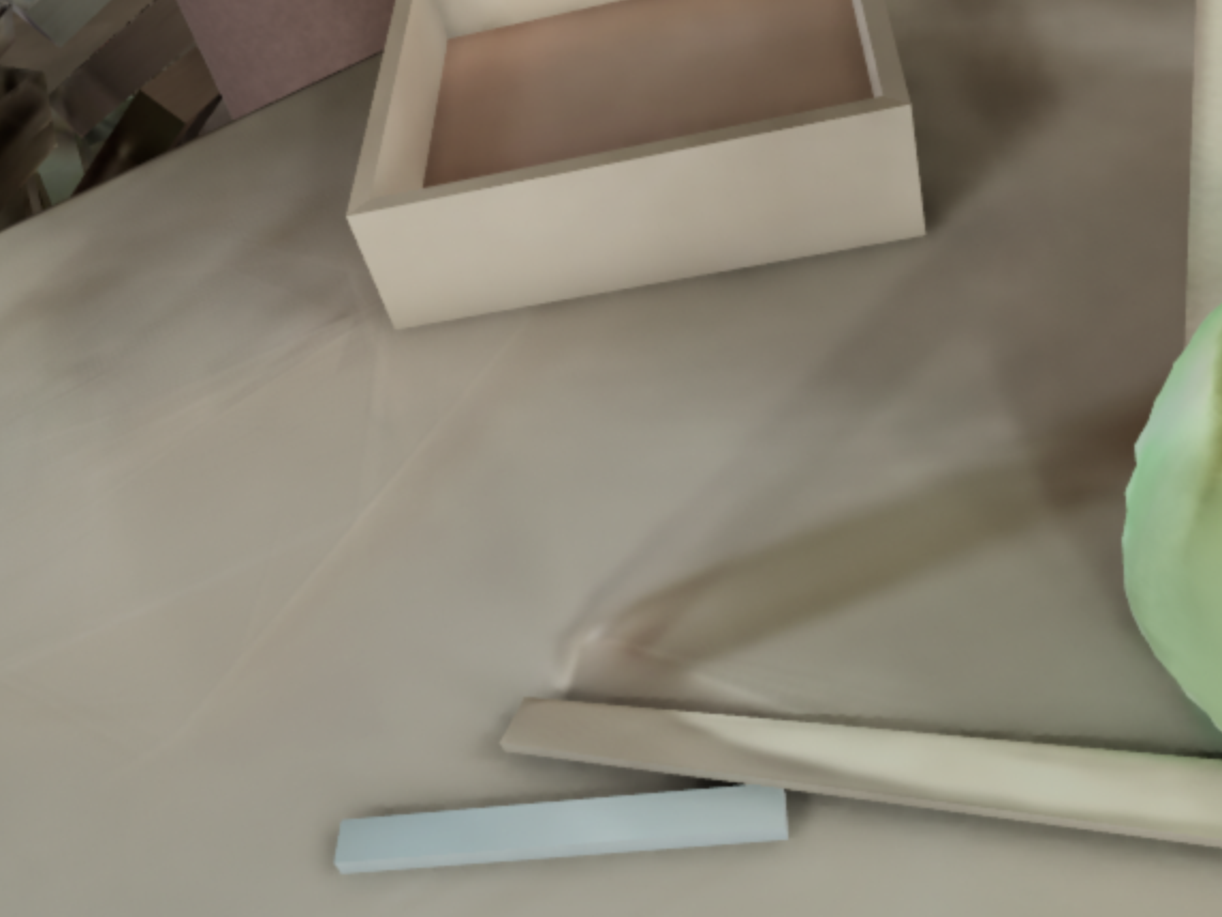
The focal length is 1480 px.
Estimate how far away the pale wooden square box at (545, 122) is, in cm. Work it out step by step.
Physical size ≈ 20.1 cm
Edge pixels: (356, 168), (894, 40)
Size in the image = √((894 − 356)² + (168 − 40)²) = 553 px
Distance = focal length × physical size / size in the image = 1480 × 20.1 / 553 = 53.8 cm
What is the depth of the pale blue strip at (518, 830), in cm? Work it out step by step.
Physical size ≈ 12.2 cm
Edge pixels: (337, 845), (785, 810)
Size in the image = √((785 − 337)² + (845 − 810)²) = 449 px
Distance = focal length × physical size / size in the image = 1480 × 12.2 / 449 = 40.2 cm
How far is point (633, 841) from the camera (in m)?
0.384
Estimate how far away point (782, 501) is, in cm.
46.0
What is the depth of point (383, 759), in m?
0.431
